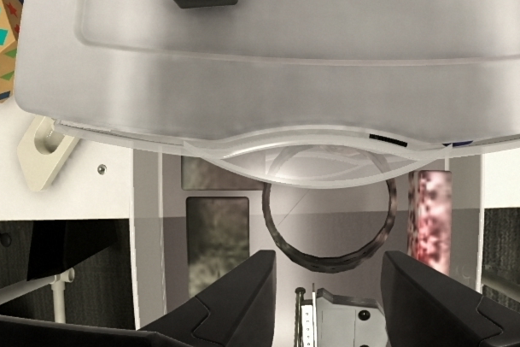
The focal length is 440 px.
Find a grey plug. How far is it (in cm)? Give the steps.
Pixel: (343, 331)
Opposite edges: (295, 326), (385, 327)
Size in pixels = √((385 - 295)² + (327 - 326)²) = 90 px
Real size ≈ 4.4 cm
Distance from the camera = focal length × real size / size in pixels = 440 × 4.4 / 90 = 21.5 cm
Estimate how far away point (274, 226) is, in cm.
21.3
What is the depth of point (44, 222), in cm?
88.2
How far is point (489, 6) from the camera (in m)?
0.111
